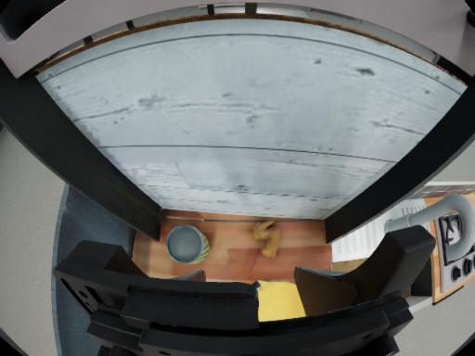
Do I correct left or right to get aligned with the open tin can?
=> Left
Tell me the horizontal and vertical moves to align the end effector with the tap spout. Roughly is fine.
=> 32 cm right and 3 cm up
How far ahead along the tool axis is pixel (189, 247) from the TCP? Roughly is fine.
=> 13 cm
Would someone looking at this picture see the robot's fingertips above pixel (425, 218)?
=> No
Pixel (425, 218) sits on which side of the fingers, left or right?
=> Right
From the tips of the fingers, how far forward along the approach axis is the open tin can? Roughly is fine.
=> 15 cm
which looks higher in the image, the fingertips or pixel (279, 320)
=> The fingertips
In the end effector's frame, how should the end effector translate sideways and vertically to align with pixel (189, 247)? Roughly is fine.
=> 9 cm left and 10 cm down
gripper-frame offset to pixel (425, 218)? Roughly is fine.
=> 33 cm right, 3 cm down and 9 cm forward
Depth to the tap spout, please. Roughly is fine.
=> 16 cm
